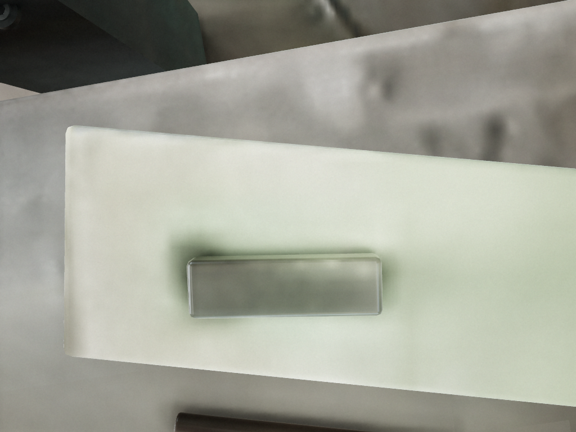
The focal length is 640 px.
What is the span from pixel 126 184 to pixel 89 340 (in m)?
0.06

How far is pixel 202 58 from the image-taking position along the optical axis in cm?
93.0

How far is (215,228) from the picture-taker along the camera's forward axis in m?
0.21

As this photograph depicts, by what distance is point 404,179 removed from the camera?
20.9cm

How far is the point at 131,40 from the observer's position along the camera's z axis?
21.03 inches

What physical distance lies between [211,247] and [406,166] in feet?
0.23

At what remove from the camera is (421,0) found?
95.3cm

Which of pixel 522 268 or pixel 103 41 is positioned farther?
pixel 103 41

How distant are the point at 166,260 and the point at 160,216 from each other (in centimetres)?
1.5

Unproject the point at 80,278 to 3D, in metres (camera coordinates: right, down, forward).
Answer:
(-0.070, 0.021, 0.216)

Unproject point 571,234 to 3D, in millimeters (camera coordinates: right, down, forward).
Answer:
(92, 6, 208)

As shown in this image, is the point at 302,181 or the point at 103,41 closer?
the point at 302,181

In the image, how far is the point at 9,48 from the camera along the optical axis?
0.47 m

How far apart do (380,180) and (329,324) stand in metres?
0.05

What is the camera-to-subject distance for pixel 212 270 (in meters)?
0.20

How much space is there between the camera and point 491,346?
212 millimetres

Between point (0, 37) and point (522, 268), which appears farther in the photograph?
point (0, 37)
